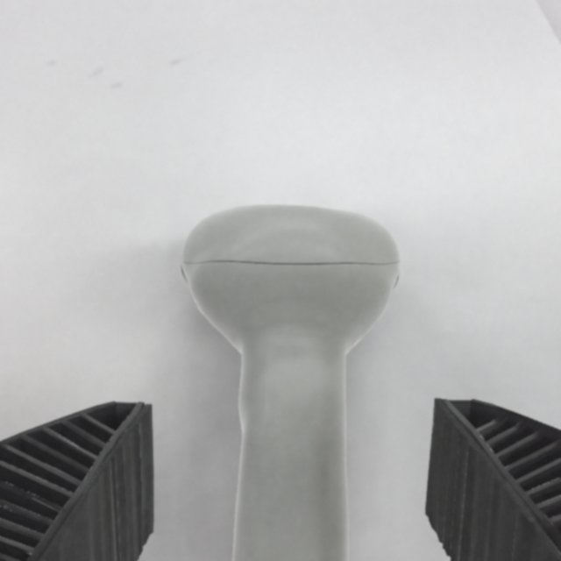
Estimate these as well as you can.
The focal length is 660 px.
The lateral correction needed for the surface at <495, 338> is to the right.
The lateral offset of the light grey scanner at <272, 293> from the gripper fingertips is 0.4 cm left.
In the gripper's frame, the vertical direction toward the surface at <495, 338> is down.
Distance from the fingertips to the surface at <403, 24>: 25.1 cm.
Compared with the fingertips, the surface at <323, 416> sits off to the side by 0.9 cm right.
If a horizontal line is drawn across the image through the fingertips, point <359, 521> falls below it.
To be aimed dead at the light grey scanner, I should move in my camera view up.
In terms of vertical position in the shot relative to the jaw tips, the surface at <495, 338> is further up.
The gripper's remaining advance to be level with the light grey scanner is 3.6 cm.
